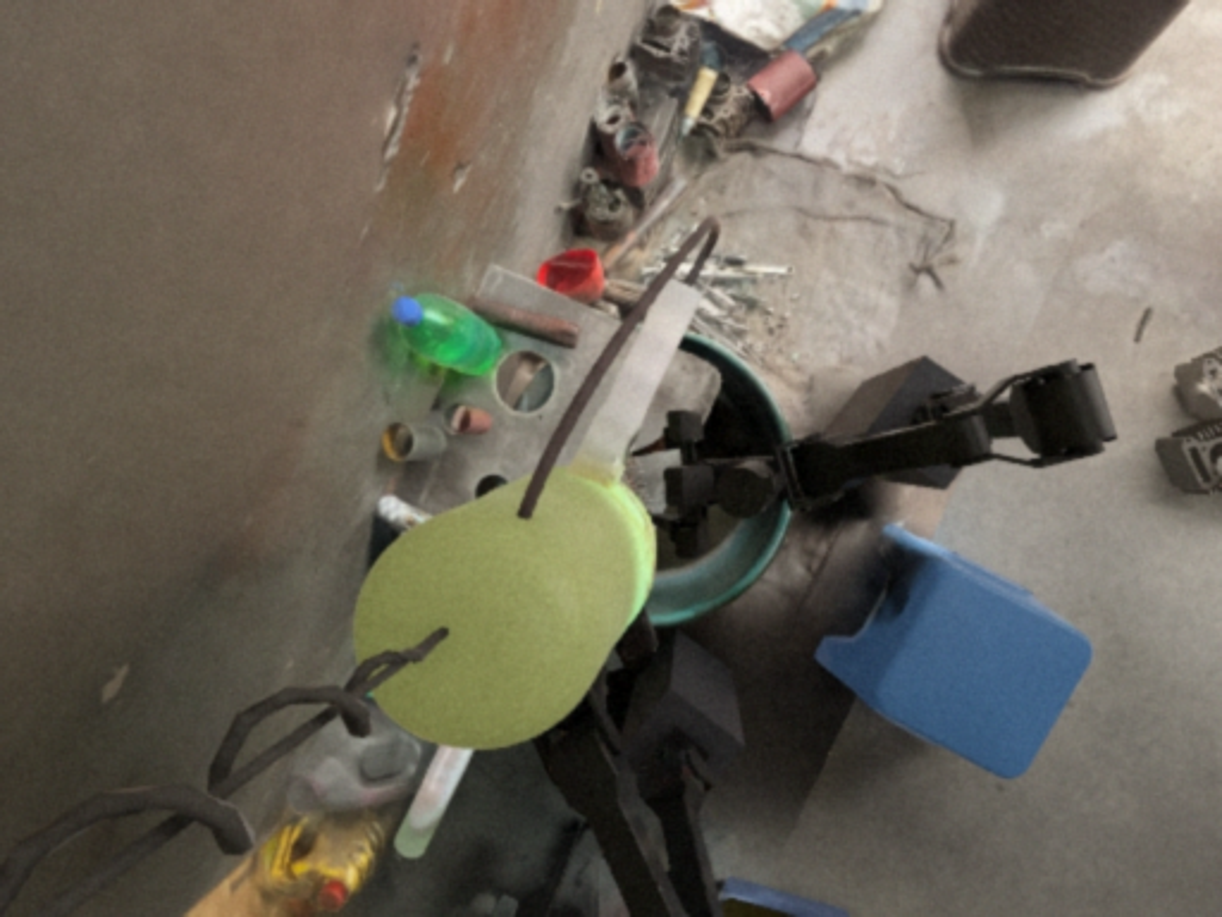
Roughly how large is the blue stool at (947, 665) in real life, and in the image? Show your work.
Real span ~ 30.4 cm
Edges: (911, 733), (998, 573)
Span in pixels = sqrt((998 - 911)**2 + (733 - 573)**2) = 182 px
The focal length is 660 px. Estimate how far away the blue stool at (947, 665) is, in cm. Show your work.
Depth = focal length * real span / span in pixels = 660 * 30.4 / 182 = 110.2 cm
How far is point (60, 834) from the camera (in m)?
0.110
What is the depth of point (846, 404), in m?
1.294
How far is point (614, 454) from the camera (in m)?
0.434
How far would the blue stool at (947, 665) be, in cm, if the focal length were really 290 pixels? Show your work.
Depth = focal length * real span / span in pixels = 290 * 30.4 / 182 = 48.4 cm
